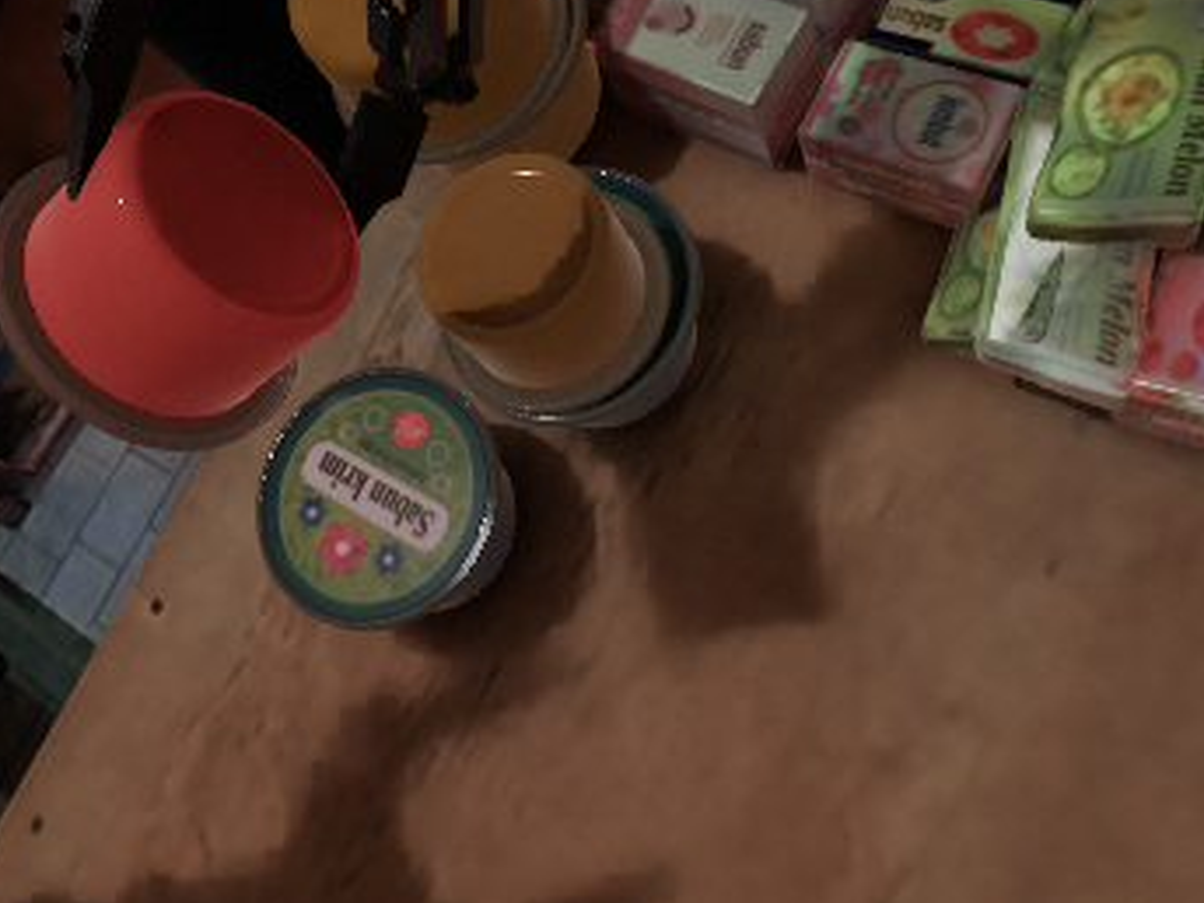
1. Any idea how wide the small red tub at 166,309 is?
91 millimeters
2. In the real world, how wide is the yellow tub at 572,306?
73 millimeters
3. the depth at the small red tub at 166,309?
300 millimeters
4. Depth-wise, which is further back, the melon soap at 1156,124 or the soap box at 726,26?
The soap box
